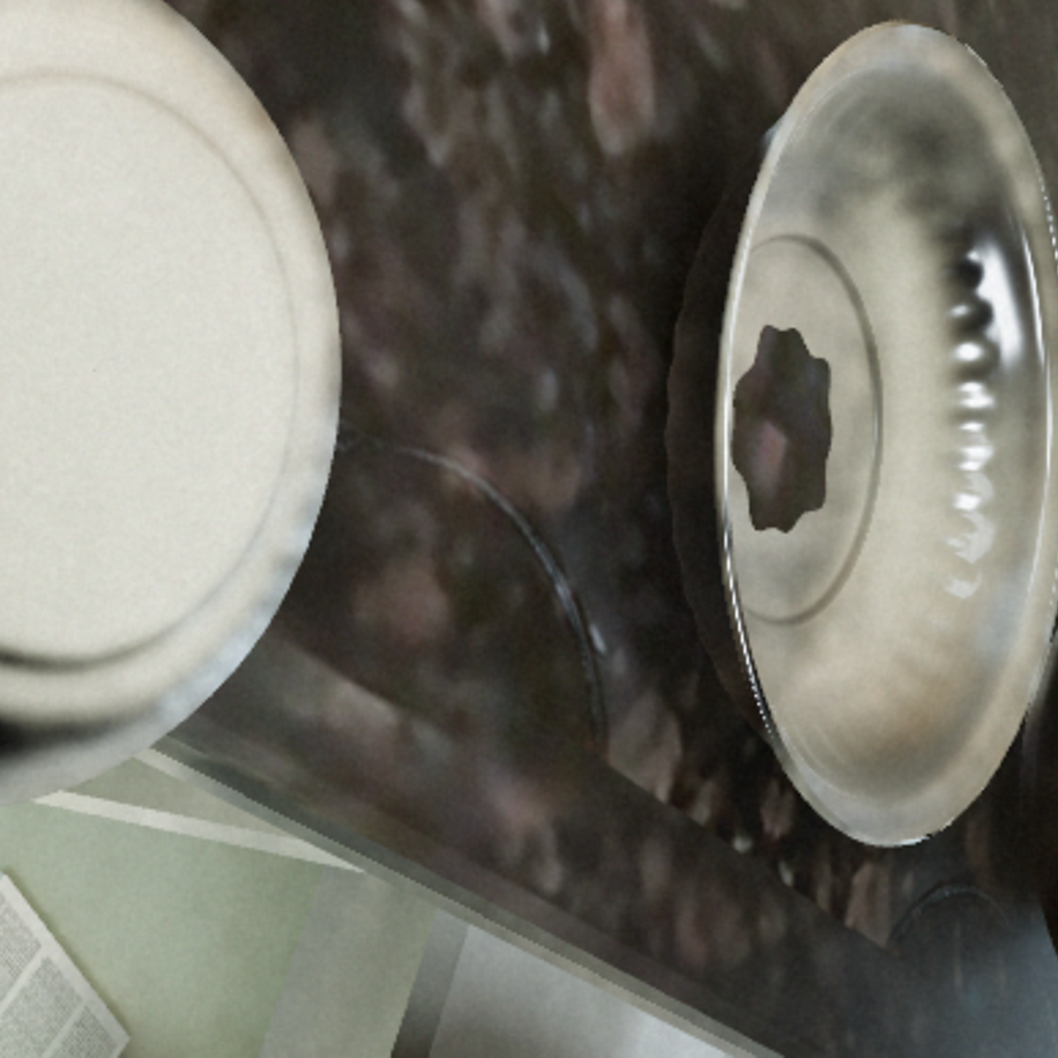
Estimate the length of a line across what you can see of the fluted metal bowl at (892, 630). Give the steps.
Real size ≈ 16.5 cm
Opposite edges: (870, 28), (870, 844)
Size in the image = 844 − 28 = 816 px
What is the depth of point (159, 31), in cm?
21.0
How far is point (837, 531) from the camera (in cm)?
42.7
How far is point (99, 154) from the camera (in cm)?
20.0
